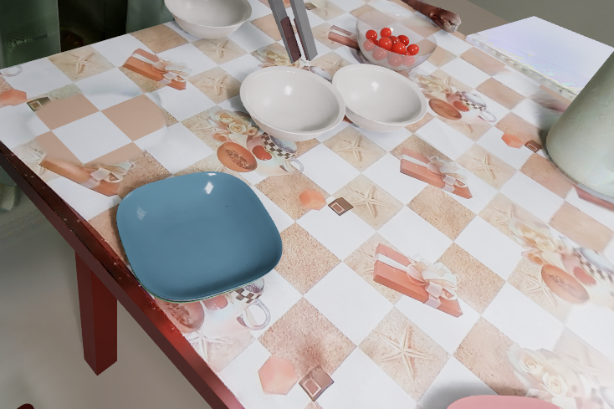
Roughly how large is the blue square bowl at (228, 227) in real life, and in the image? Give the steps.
Actual size ~ 14.6 cm
Edges: (127, 257), (267, 210)
Apparent size = sqrt((267 - 127)**2 + (257 - 210)**2) = 148 px
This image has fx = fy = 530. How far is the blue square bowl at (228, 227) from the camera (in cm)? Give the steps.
Distance from the camera = focal length * actual size / apparent size = 530 * 14.6 / 148 = 52.3 cm
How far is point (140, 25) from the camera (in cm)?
131.0
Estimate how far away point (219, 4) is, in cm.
87.4
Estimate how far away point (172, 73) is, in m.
0.747
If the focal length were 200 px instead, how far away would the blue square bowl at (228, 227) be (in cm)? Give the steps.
Distance from the camera = focal length * actual size / apparent size = 200 * 14.6 / 148 = 19.7 cm
